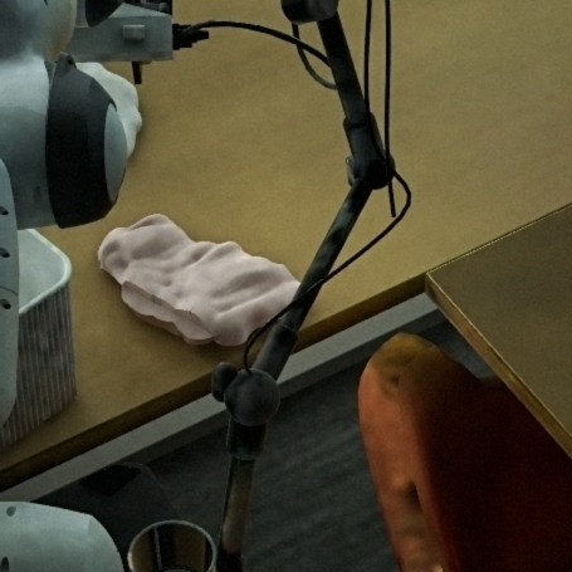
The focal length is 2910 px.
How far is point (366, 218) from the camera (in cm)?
268.3
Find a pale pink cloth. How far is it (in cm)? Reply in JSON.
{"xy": [205, 301], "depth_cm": 256.0}
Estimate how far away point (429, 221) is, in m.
2.678
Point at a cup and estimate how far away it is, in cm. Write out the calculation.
Position in the image: (174, 548)
Edge pixels: (128, 561), (216, 561)
Size in pixels = 216 − 128 = 88 px
True size ≈ 7.0 cm
Distance from the camera = focal length × true size ÷ size in pixels = 2910 × 7.0 ÷ 88 = 231.5 cm
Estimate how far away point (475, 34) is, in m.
2.849
